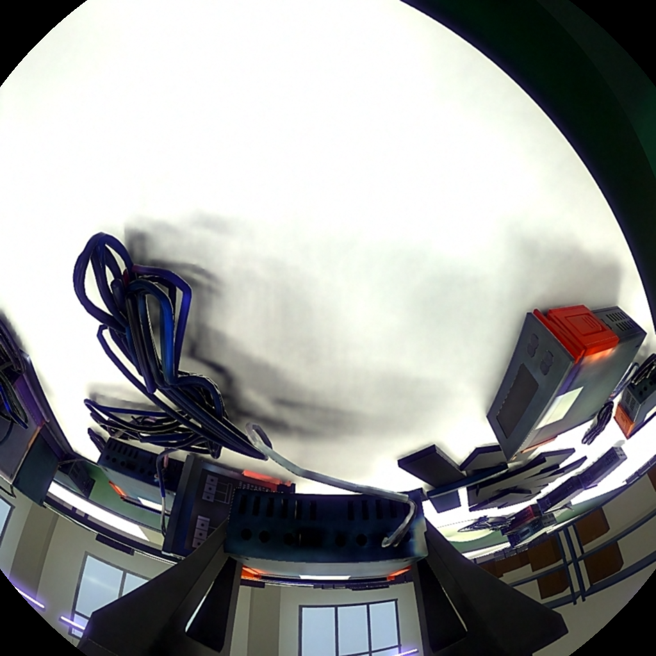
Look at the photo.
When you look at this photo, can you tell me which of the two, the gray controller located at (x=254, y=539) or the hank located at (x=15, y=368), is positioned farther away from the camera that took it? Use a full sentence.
Between the gray controller located at (x=254, y=539) and the hank located at (x=15, y=368), the one lying at greater depth is the hank.

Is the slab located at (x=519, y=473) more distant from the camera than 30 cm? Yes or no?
no

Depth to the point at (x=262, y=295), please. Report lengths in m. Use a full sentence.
The z-distance from the camera to the point at (x=262, y=295) is 0.099 m.

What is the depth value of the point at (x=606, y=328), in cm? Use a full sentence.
The distance between the lens and the point at (x=606, y=328) is 8.2 cm.

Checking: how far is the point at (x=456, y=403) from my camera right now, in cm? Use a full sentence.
From the lens, the point at (x=456, y=403) is about 13.8 cm away.

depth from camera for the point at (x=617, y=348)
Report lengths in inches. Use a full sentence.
The estimated depth of the point at (x=617, y=348) from the camera is 3.2 in.

